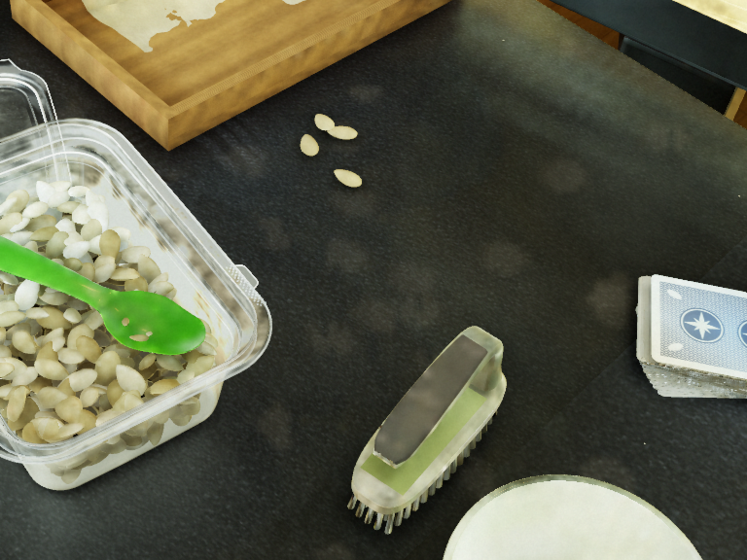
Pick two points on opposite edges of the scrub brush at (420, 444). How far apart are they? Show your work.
Actual size ≈ 10.1 cm
Opposite edges: (366, 512), (501, 344)
Size in pixels = √((501 − 366)² + (512 − 344)²) = 216 px
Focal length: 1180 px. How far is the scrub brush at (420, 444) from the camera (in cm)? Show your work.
Depth = focal length × actual size ÷ size in pixels = 1180 × 10.1 ÷ 216 = 55.2 cm
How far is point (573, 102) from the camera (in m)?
0.784
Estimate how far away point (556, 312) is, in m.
0.660
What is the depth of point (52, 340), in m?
0.553
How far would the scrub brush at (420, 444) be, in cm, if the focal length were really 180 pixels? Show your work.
Depth = focal length × actual size ÷ size in pixels = 180 × 10.1 ÷ 216 = 8.4 cm
